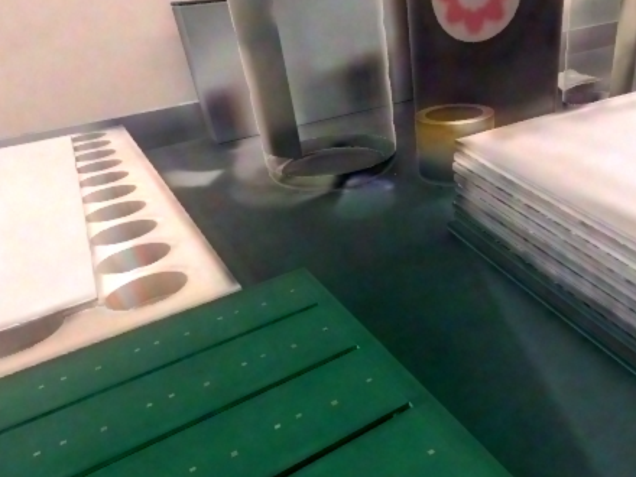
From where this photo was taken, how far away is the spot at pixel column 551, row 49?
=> 33.7 centimetres
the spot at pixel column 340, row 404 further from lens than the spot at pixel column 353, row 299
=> nope
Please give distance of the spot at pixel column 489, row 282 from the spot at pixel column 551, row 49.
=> 22.2 centimetres
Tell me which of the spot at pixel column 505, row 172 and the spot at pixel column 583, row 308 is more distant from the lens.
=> the spot at pixel column 505, row 172
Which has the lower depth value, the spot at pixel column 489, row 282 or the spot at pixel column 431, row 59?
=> the spot at pixel column 489, row 282
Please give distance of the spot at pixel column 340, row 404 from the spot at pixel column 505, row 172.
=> 13.8 centimetres
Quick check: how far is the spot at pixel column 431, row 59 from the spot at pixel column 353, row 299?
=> 22.2 centimetres
